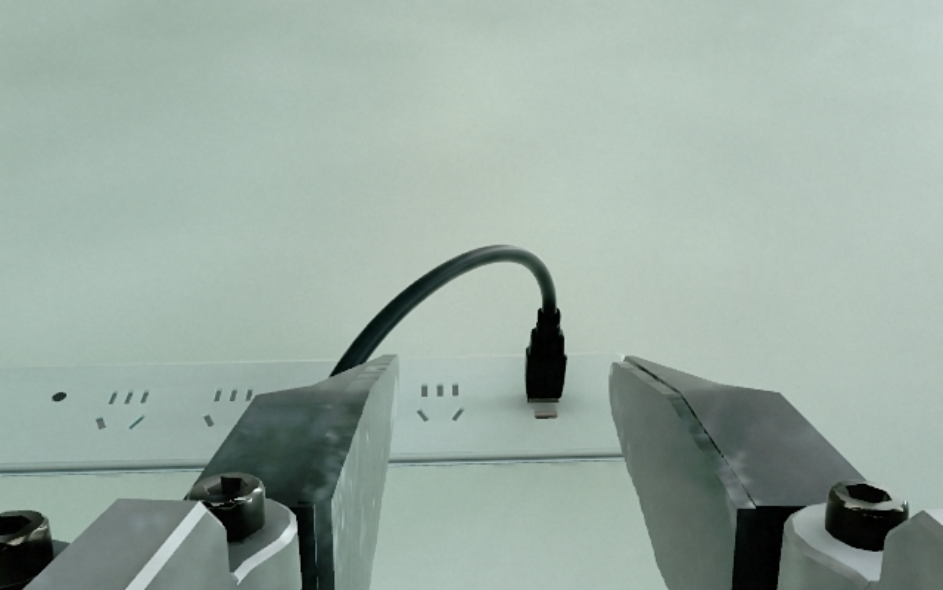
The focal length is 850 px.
A straight line from the usb cable plug near (541, 378) to the black usb cable near (520, 254) would be 8 cm long.
Ranking the usb cable plug near (541, 378) and the black usb cable near (520, 254) by depth, the farther comes out as the usb cable plug.
